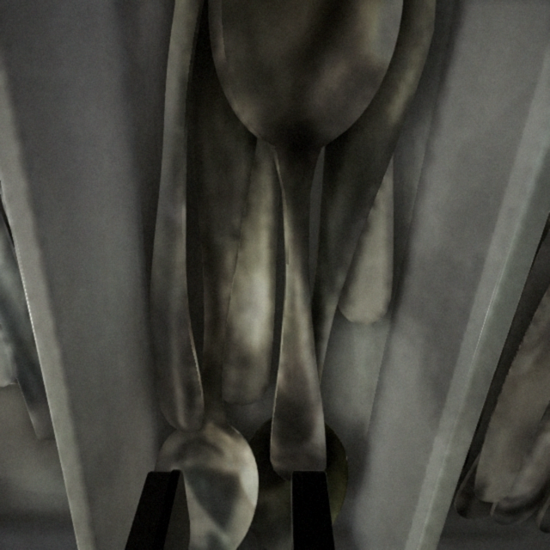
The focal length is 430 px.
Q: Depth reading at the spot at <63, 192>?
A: 8.4 centimetres
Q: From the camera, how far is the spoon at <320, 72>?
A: 8.3 centimetres
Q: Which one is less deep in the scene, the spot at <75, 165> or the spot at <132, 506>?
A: The spot at <75, 165>
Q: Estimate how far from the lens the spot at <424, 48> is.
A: 9.2 centimetres
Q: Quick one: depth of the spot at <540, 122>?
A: 7.3 centimetres
